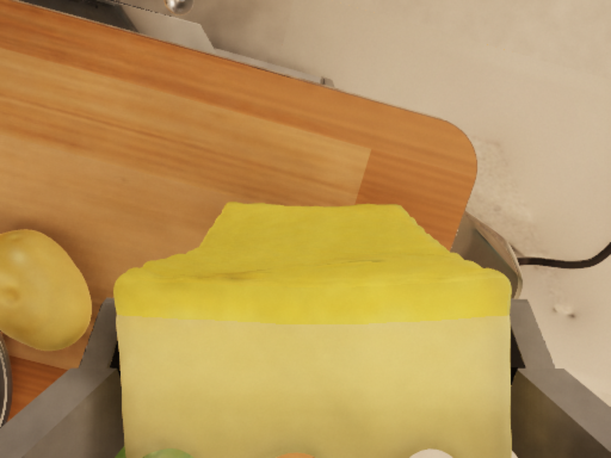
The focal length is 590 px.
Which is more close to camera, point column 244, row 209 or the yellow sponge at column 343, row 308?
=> The yellow sponge at column 343, row 308 is the nearer one.
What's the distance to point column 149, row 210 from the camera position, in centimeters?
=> Around 21.8 cm.
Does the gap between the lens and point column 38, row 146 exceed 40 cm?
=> No
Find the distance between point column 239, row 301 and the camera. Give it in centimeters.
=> 8.2 cm.
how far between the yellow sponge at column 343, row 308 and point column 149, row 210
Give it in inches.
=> Straight line: 5.9 in.
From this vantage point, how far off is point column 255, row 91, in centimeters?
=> Around 20.5 cm.
